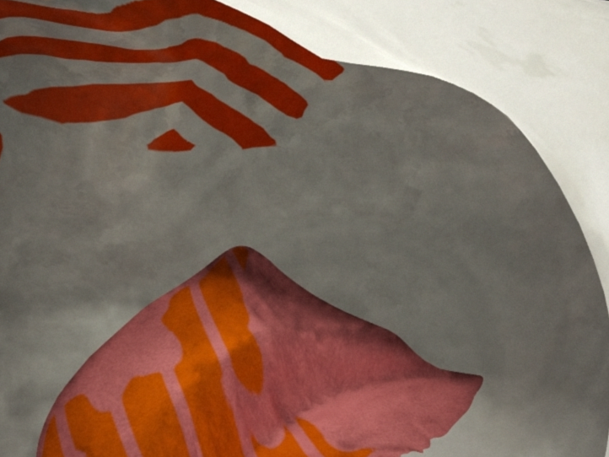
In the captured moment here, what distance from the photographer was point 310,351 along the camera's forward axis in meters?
0.298

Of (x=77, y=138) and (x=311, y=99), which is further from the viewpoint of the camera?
(x=311, y=99)

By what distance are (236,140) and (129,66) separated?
0.385ft

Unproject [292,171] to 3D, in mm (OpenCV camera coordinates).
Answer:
(-8, -38, 422)

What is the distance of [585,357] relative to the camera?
0.290m

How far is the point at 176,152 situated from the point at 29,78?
82 millimetres

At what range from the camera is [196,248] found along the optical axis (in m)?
0.388

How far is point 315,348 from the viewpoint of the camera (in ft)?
0.981

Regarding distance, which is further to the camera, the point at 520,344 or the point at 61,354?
the point at 61,354

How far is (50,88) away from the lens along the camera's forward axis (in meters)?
0.291

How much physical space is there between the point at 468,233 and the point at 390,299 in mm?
67

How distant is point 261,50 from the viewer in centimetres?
32.8

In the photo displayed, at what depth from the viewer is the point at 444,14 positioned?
0.544 ft

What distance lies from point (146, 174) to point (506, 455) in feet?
0.724

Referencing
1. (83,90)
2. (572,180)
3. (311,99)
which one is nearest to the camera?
(572,180)

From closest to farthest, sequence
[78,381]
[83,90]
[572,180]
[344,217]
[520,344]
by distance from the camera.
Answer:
[572,180] < [78,381] < [83,90] < [520,344] < [344,217]

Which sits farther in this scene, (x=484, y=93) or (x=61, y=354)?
(x=61, y=354)

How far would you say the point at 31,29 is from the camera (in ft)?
0.836

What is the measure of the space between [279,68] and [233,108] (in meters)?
0.035

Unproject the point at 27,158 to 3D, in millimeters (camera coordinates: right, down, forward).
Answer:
(-141, -36, 316)

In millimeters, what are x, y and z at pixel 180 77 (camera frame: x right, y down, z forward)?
(-59, -71, 294)

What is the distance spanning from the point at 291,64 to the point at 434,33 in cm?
20.1

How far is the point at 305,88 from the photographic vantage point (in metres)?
0.375
